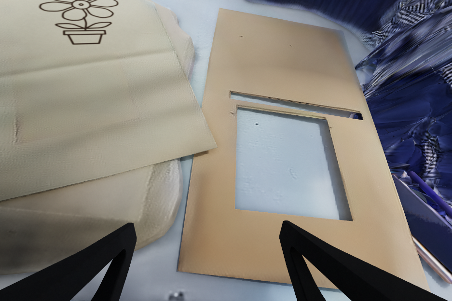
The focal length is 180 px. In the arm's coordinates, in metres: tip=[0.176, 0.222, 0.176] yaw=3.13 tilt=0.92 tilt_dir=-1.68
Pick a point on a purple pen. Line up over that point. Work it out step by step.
Purple pen: at (426, 186)
Where the gripper would land: (194, 245)
Offset right in the image ≈ 0.386 m
Offset up in the image ≈ 0.096 m
Image right, in the arm's axes = (cos(yaw), sin(yaw)) = (cos(3.13), sin(3.13)) = (-1.000, 0.012)
Image up, in the arm's axes = (-sin(yaw), cos(yaw)) = (-0.012, -1.000)
Move = offset right × image right + offset up × image up = 0.386 × (-1.000, 0.012) + 0.096 × (-0.012, -1.000) = (-0.387, -0.091) m
Target = tip + move = (0.176, 0.222) + (-0.387, -0.091) = (-0.211, 0.131) m
Distance to move = √((-0.387)² + (-0.091)²) = 0.398 m
Already lined up (within 0.02 m)? 0.398 ≥ 0.02, so no
